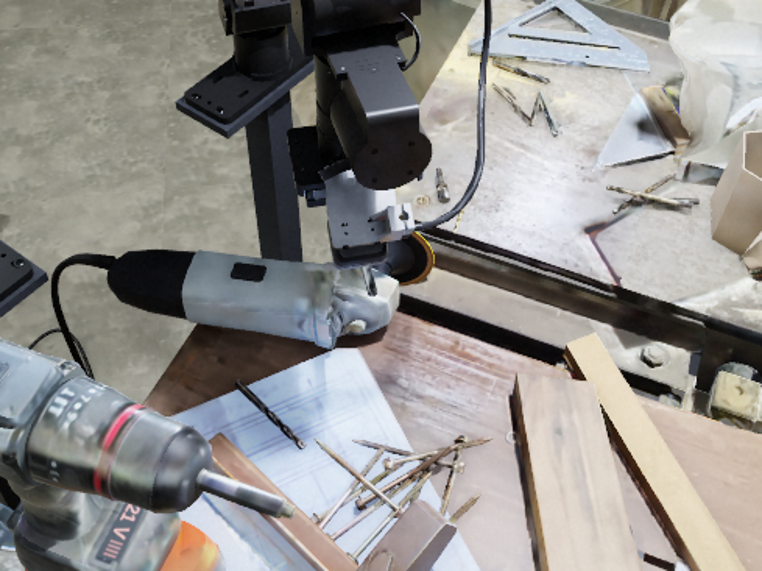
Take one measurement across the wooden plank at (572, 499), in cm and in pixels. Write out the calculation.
Real size ≈ 7.3 cm
Opposite edges: (531, 506), (621, 491)
Size in pixels = √((621 - 531)² + (506 - 491)²) = 91 px
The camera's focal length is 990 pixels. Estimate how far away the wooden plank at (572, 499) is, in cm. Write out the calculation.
Depth = focal length × real size / size in pixels = 990 × 7.3 / 91 = 79.4 cm
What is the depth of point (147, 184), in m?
2.198
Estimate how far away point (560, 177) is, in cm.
110.3
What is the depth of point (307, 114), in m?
2.357
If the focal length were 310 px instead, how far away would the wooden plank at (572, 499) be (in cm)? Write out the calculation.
Depth = focal length × real size / size in pixels = 310 × 7.3 / 91 = 24.9 cm
